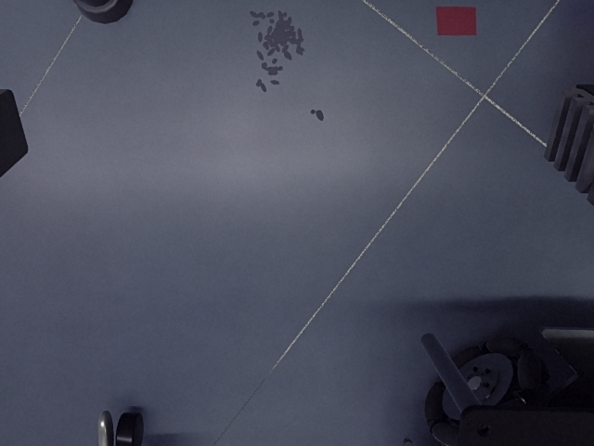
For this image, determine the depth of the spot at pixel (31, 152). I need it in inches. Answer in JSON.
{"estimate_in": 28.2}
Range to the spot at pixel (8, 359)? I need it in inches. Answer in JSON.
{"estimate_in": 30.5}
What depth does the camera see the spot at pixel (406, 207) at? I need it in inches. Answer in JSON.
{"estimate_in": 29.1}
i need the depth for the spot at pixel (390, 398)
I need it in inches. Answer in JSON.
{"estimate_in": 31.4}
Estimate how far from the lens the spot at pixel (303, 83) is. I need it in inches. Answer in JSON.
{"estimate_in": 27.7}
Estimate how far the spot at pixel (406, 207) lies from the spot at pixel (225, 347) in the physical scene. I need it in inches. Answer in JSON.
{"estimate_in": 13.1}
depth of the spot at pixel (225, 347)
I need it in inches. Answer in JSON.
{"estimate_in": 30.6}
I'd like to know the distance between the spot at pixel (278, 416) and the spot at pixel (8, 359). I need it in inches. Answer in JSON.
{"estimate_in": 16.1}
